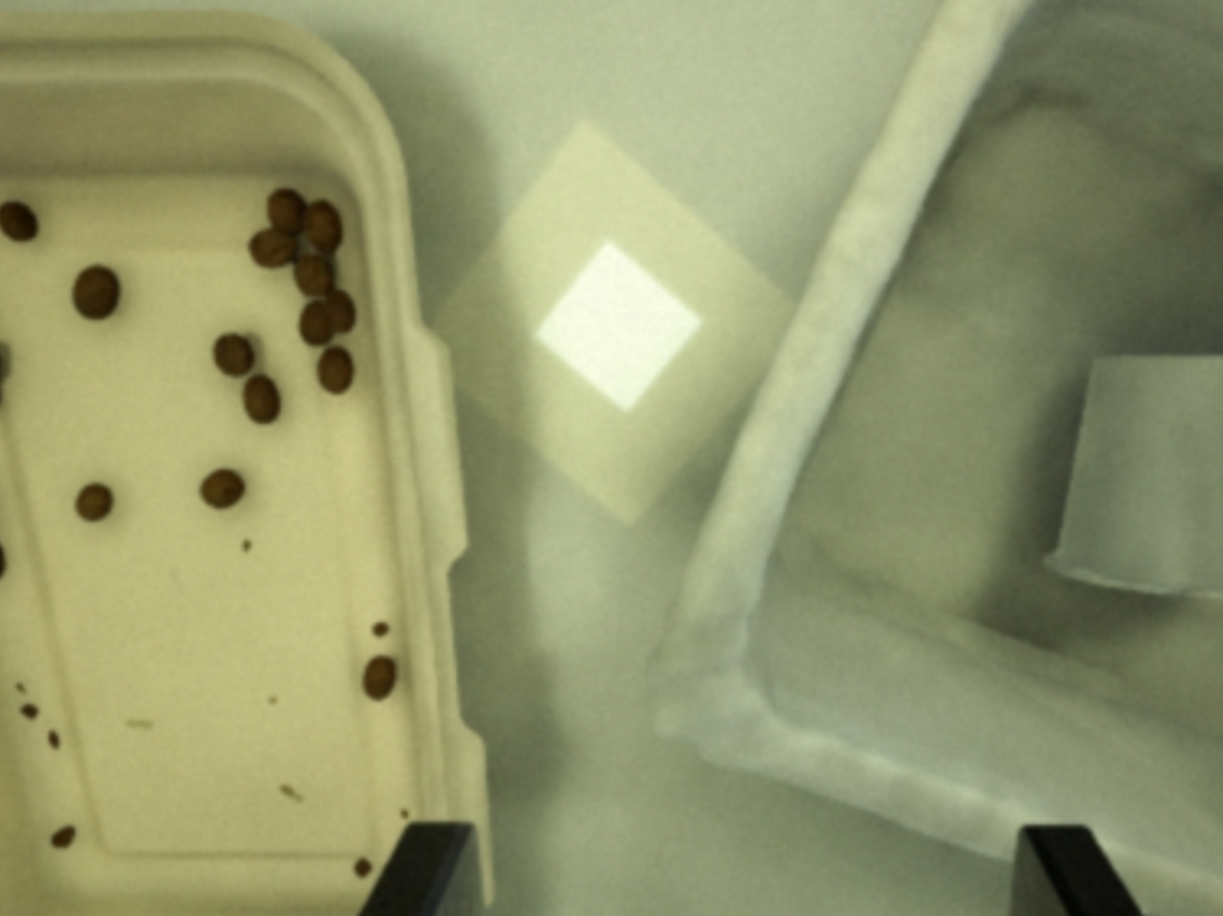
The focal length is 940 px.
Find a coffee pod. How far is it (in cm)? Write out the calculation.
Location: (1156, 444)
Opposite edges: (1175, 355), (1175, 595)
Apparent size = 595 - 355 = 240 px
Real size: about 4.5 cm
Depth = focal length * real size / apparent size = 940 * 4.5 / 240 = 17.6 cm
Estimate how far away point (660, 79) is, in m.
0.20
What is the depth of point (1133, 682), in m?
0.23
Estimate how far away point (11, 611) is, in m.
0.24
